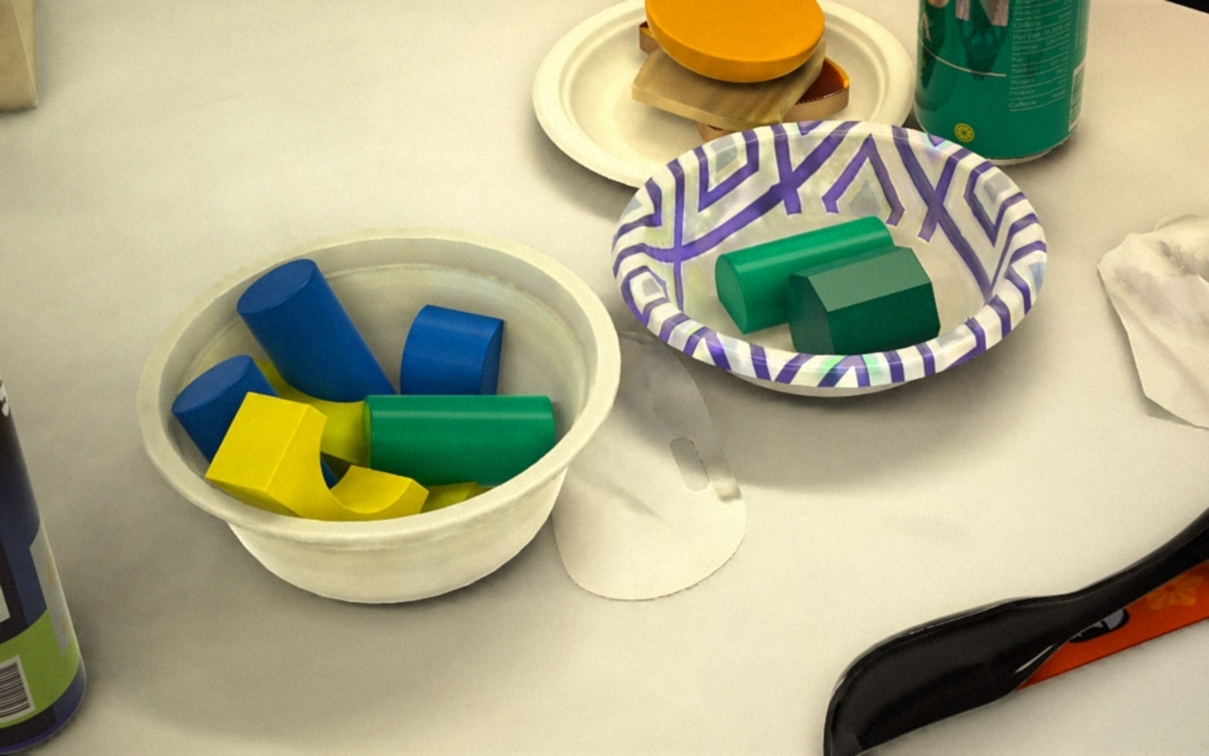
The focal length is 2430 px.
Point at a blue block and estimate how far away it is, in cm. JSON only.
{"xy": [322, 360], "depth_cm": 79.8}
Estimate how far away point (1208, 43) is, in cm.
99.8
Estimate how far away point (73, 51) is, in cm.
104.6
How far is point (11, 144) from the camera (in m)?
0.994
